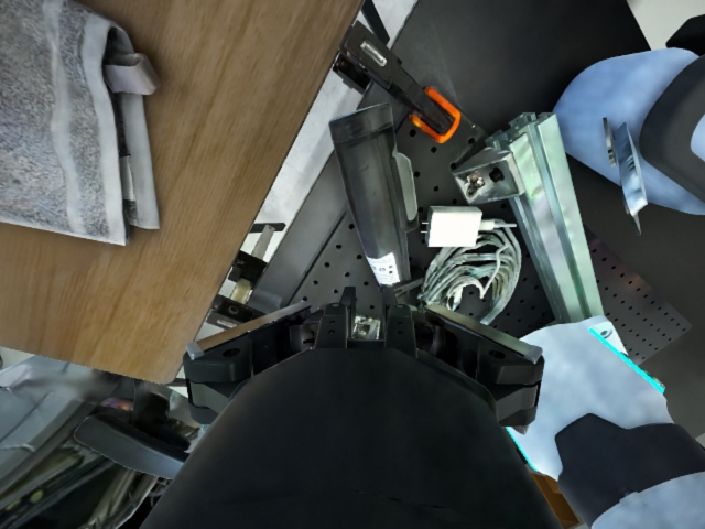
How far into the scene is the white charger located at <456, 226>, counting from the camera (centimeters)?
24.9 cm
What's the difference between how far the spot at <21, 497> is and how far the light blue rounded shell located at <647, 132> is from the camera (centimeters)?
38.2 cm
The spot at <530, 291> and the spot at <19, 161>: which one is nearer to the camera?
the spot at <19, 161>
